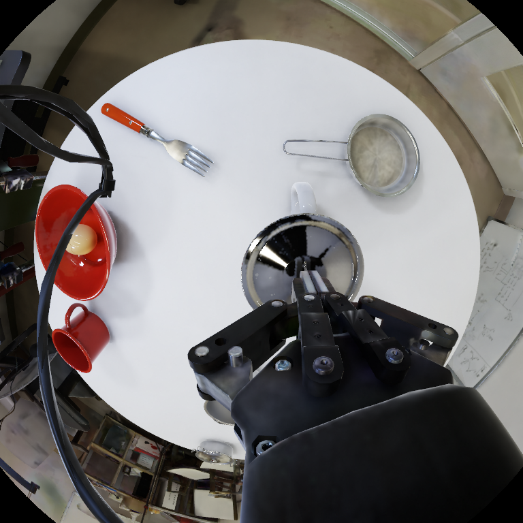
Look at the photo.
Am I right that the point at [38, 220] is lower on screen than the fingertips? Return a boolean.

False.

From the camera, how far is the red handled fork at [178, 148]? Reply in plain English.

The camera is 9.5 inches from the red handled fork.

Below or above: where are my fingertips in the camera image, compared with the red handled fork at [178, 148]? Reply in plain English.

The fingertips appear below the red handled fork at [178, 148] in the camera image.

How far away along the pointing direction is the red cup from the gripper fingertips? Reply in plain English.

Around 2.5 inches forward.

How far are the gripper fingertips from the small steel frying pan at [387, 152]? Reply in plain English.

Close to 8.2 inches.

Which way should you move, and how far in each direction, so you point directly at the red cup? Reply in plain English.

Roughly 12.3 inches to the left and 5.6 inches down.

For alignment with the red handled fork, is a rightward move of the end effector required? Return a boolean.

False

